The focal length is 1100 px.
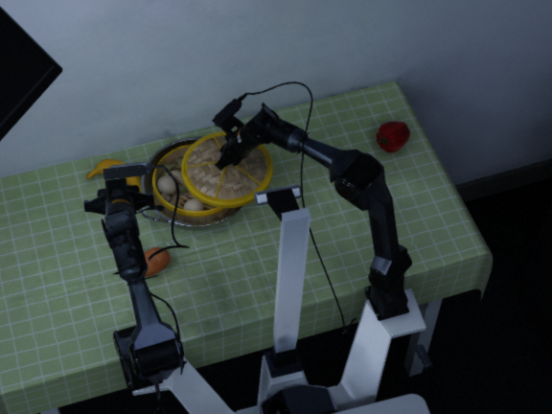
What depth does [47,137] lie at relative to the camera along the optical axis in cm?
277.8

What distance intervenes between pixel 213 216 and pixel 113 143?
375 mm

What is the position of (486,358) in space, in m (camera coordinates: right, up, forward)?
(0.644, -0.465, 3.372)

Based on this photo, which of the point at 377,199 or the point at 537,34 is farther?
the point at 537,34

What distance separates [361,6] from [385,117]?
13.28 inches

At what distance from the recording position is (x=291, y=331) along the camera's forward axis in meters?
2.386

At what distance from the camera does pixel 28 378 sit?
2505 millimetres

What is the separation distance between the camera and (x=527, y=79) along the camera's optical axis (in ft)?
10.766

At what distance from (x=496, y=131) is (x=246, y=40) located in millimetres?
1063

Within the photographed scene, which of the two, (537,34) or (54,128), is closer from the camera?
(54,128)

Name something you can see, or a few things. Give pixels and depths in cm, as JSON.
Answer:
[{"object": "silver pot", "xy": [214, 224], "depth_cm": 269.6}, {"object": "red bell pepper", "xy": [386, 141], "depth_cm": 287.3}]

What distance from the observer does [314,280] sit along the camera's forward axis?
2.671 meters

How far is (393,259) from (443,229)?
1.170ft

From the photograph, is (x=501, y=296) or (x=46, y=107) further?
(x=501, y=296)

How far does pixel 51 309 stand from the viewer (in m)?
2.610

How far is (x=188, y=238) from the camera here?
273.5 centimetres

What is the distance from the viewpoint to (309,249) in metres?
2.722

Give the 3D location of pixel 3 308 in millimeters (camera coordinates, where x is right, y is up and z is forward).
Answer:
(-648, -240, 2610)
